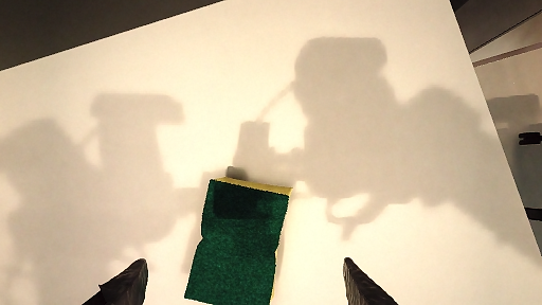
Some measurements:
**Question:** With depth held fixed, what translation aligns the gripper with the spot at pixel (328, 72)?
Options: 70 millimetres left and 96 millimetres up | 70 millimetres left and 96 millimetres down | 70 millimetres right and 96 millimetres up | 70 millimetres right and 96 millimetres down
**Answer:** 70 millimetres right and 96 millimetres up

**Question:** What is the separation between the fingertips and the spot at pixel (472, 161)?
Options: 561 millimetres | 146 millimetres | 228 millimetres | 358 millimetres
**Answer:** 228 millimetres

**Question:** State the lateral offset of the spot at pixel (285, 252) with respect to the gripper tips.
Options: 26 millimetres left | 26 millimetres right
**Answer:** 26 millimetres right

**Question:** Depth of the spot at pixel (285, 252) from the viewer?
Options: 199 millimetres | 118 millimetres | 41 millimetres | 70 millimetres
**Answer:** 199 millimetres

